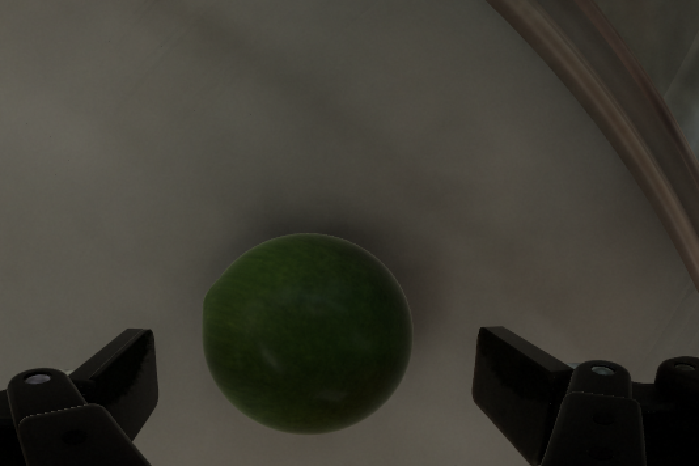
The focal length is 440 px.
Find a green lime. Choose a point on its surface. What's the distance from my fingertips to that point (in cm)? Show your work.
Where the fingertips would meet: at (315, 352), depth ≈ 12.1 cm
Green lime: at (276, 323), depth ≈ 9.9 cm
Forward = object depth − fingertip depth = 9.9 − 12.1 = -2.2 cm
Right of the fingertips ≈ -1.0 cm
Down from the fingertips ≈ -1.3 cm
Total distance = √(forward² + right² + down²) = √((-2.2)² + (-1.0)² + (-1.3)²) = 2.7 cm
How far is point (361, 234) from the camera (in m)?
0.148
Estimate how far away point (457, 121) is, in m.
0.136
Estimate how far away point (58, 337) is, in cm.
16.1
